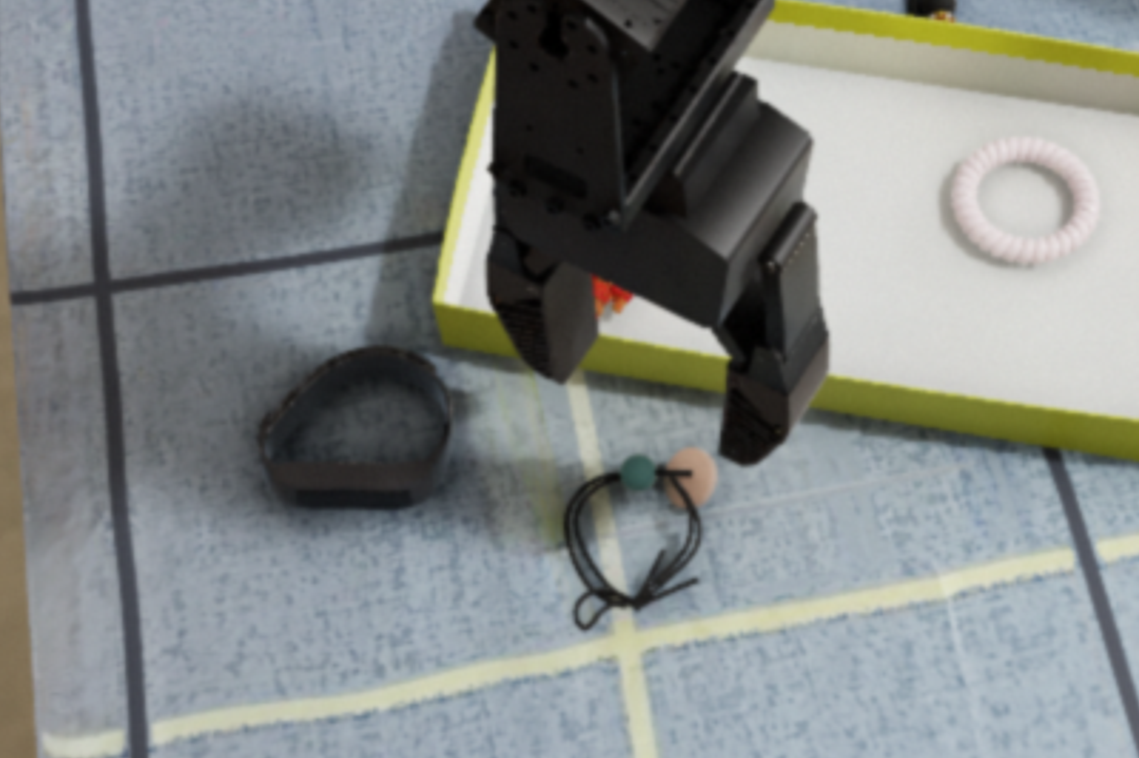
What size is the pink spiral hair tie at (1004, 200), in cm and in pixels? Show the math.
Real size: about 5.4 cm
Opposite edges: (953, 200), (1099, 200)
Size in the image = 1099 - 953 = 146 px
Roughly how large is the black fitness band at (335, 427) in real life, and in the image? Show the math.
Real size: about 6.7 cm
Opposite edges: (259, 427), (452, 427)
Size in the image = 452 - 259 = 193 px
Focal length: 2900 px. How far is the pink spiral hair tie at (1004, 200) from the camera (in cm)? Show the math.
Distance from the camera = focal length * real size / size in the image = 2900 * 5.4 / 146 = 107.3 cm
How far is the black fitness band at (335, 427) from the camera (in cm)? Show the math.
Distance from the camera = focal length * real size / size in the image = 2900 * 6.7 / 193 = 100.7 cm
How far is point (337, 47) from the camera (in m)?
1.130
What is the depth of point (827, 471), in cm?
101.7
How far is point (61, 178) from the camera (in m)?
1.090
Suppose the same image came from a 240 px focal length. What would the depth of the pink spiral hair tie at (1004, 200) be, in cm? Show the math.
Distance from the camera = focal length * real size / size in the image = 240 * 5.4 / 146 = 8.9 cm
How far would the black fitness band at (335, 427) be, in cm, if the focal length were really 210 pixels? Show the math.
Distance from the camera = focal length * real size / size in the image = 210 * 6.7 / 193 = 7.3 cm
